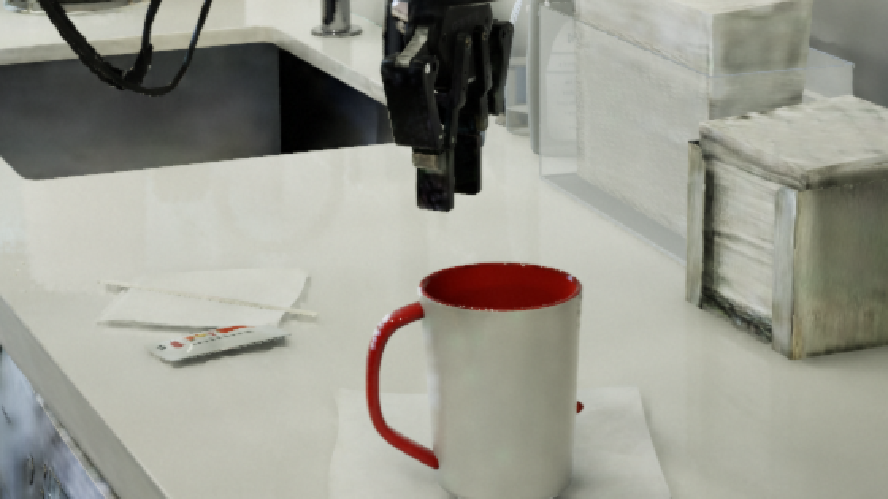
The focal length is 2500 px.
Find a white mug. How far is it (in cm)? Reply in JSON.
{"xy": [489, 384], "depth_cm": 131.6}
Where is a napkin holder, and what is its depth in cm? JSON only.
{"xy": [858, 265], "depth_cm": 157.7}
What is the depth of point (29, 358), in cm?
166.8
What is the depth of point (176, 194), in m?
2.001
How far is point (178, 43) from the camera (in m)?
2.664
